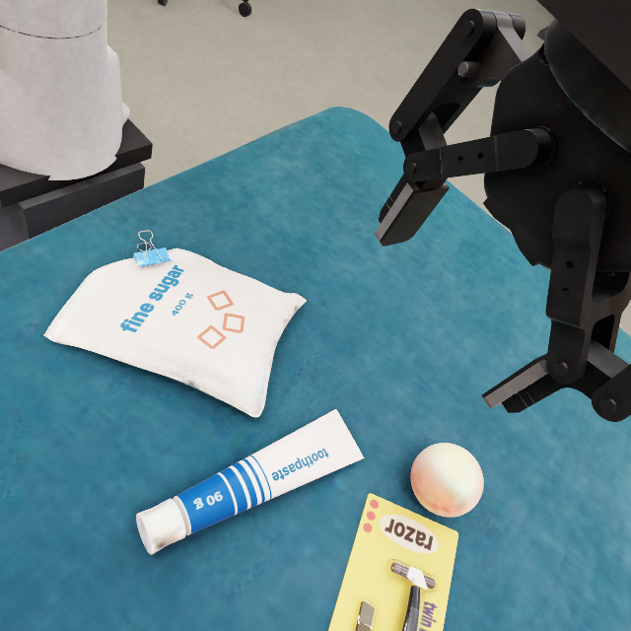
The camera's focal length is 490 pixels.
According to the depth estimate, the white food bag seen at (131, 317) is 441 mm from the camera.
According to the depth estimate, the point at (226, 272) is 488 mm from the camera.
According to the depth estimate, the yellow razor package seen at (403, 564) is 412 mm from the camera.
